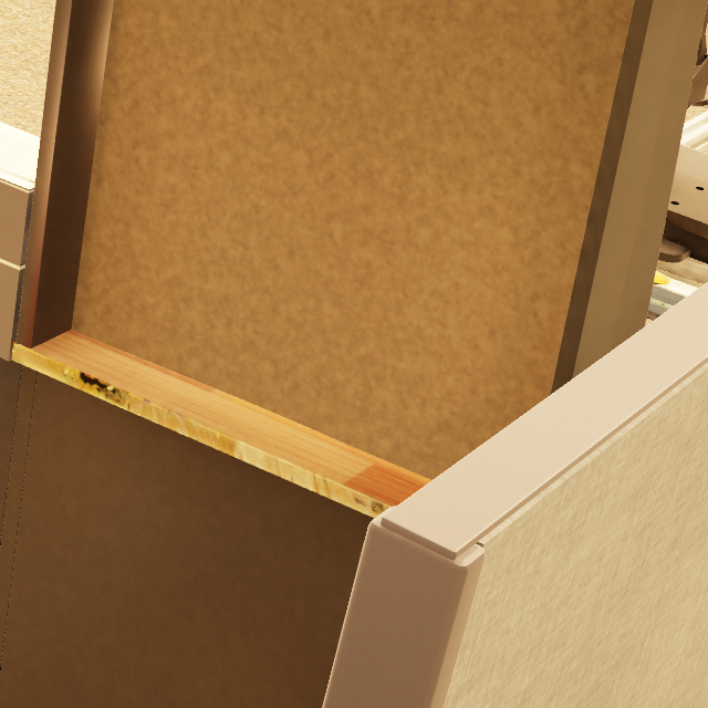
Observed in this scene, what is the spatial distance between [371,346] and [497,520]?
54.8 centimetres

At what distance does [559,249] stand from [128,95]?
0.273m

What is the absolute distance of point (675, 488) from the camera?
1.200m

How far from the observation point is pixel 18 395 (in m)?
1.655

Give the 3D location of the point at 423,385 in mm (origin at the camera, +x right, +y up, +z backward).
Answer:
(38, -17, -1545)

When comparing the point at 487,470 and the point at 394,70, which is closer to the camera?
the point at 487,470

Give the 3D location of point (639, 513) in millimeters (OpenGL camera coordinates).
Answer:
(117, -66, -1167)

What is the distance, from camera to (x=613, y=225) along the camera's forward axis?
4.656 ft

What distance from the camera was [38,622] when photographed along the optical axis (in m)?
1.700

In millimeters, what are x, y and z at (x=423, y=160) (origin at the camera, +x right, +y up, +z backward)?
(36, 102, -1502)

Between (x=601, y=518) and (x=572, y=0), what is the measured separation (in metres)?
0.393

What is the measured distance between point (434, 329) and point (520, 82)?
0.496ft

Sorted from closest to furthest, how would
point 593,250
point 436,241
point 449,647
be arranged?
point 449,647, point 593,250, point 436,241

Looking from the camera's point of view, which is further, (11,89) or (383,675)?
(11,89)

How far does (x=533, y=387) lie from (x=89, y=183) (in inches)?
11.55

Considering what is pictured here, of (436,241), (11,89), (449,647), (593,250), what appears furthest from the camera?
(11,89)

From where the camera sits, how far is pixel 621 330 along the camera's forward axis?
1.482 m

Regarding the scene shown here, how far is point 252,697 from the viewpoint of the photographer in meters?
1.630

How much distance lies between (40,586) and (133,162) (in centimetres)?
27.0

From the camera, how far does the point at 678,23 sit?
1399 mm

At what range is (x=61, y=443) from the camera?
1649 mm

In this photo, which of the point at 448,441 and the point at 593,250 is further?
the point at 448,441

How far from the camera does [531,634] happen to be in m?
1.100
